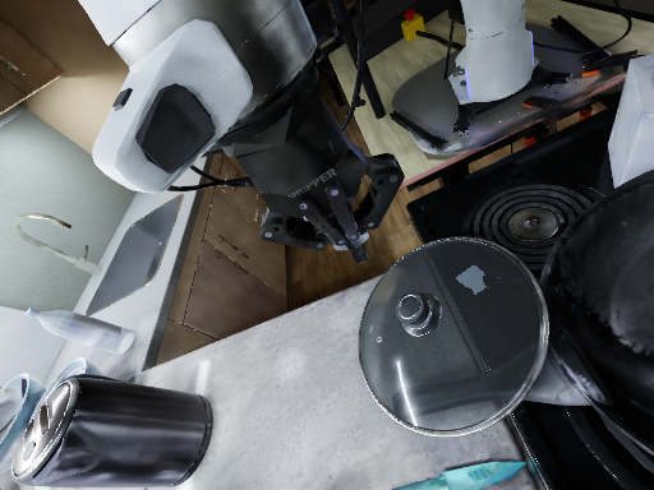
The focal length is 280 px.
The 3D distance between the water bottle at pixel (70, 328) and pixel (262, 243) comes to 1021 millimetres.
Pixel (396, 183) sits 207 millimetres from the camera.
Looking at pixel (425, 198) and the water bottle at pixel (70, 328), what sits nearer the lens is pixel (425, 198).
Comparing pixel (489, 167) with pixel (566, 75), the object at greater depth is pixel (566, 75).
